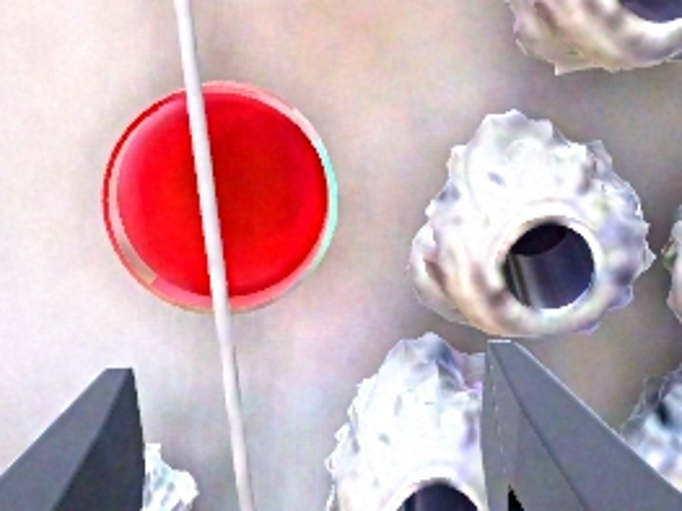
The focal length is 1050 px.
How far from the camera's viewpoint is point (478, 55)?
0.657ft

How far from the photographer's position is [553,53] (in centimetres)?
17.7

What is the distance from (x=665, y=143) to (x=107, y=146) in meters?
0.108

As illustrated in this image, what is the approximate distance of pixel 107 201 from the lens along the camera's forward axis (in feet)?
0.636

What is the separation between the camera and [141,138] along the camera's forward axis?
0.197 meters

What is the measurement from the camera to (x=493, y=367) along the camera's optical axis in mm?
106

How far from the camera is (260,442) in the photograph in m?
0.221

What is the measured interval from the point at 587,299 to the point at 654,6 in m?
0.051

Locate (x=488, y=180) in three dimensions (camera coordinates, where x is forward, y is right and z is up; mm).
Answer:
(174, 24, 13)

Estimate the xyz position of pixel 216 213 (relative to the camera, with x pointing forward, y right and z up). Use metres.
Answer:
(0.193, -0.023, 0.008)

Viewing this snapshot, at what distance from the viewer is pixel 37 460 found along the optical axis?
8.9 cm

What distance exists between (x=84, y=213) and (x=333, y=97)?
5.5cm

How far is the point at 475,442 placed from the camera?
0.601 ft

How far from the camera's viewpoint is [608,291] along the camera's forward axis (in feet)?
0.561

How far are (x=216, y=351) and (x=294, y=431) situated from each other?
0.92 inches

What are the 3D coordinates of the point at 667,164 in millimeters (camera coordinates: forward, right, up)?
(207, 63, 18)
